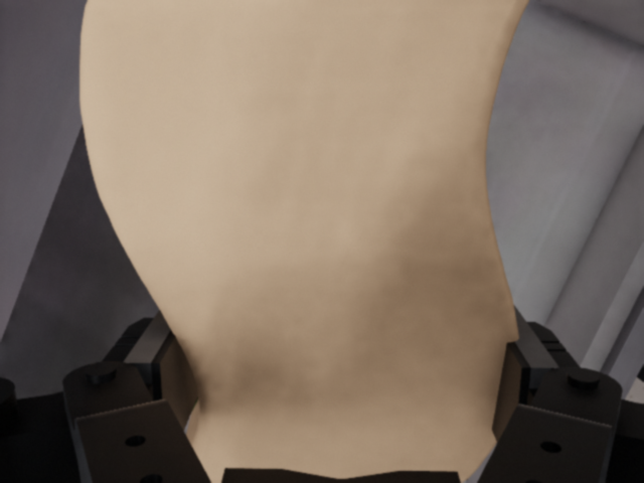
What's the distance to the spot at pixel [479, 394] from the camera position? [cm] ~13.3 cm.
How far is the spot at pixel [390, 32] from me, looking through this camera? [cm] ~9.7 cm.
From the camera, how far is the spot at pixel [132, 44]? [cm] ~9.9 cm.
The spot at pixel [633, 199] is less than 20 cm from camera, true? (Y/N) N.
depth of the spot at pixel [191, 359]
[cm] ~13.2 cm.
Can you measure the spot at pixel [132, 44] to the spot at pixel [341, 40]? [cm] ~3.1 cm.
